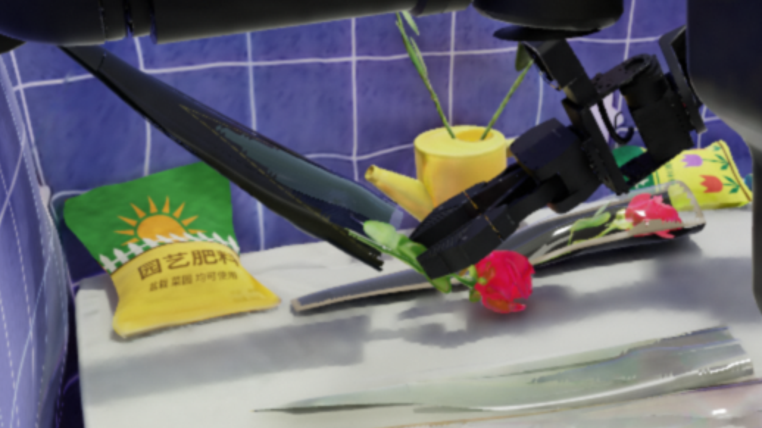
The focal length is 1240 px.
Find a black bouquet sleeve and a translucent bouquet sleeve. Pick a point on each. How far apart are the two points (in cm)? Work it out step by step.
Black bouquet sleeve: pixel (275, 172), depth ≈ 107.3 cm
Translucent bouquet sleeve: pixel (572, 375), depth ≈ 107.8 cm
Gap in the image plane ≈ 31.1 cm
Depth gap = 107.8 − 107.3 = 0.5 cm
Total distance = √(gap in the image plane² + depth gap²) = √(31.1² + 0.5²) = 31.1 cm
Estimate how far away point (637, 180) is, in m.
1.168
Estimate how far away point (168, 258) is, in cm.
124.0
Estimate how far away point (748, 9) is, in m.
0.692
